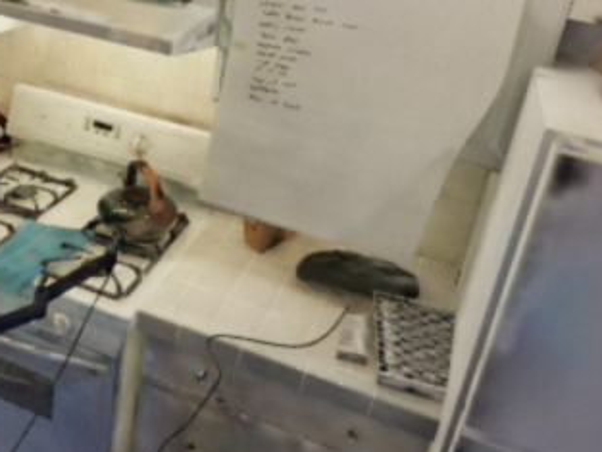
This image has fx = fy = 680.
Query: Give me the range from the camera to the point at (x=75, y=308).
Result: About 168 centimeters
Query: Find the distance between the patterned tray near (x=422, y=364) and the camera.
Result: About 167 centimeters
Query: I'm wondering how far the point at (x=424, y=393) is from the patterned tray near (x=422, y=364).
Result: About 7 centimeters
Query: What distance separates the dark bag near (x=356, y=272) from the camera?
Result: About 191 centimeters
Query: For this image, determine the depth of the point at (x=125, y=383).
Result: About 178 centimeters
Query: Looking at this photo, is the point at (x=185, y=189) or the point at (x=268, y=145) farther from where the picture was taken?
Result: The point at (x=185, y=189)
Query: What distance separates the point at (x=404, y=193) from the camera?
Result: About 166 centimeters
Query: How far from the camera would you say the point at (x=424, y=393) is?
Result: About 162 centimeters
